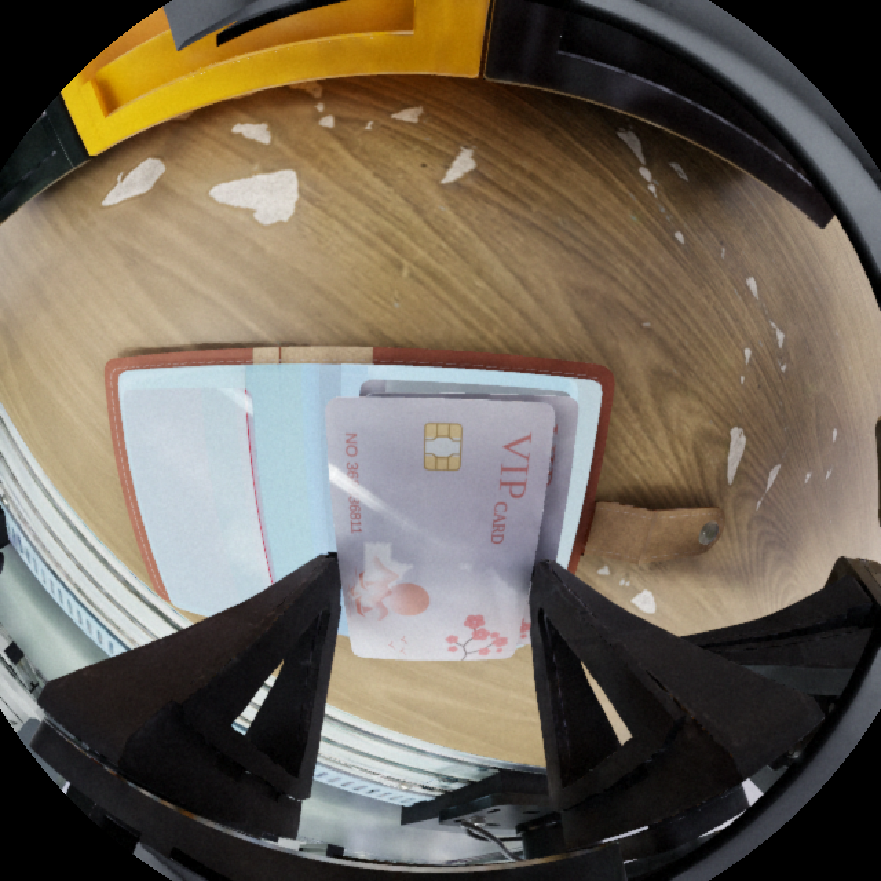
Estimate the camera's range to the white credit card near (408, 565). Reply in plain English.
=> It's about 9 cm away.
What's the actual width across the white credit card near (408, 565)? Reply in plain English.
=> 5 cm, roughly.
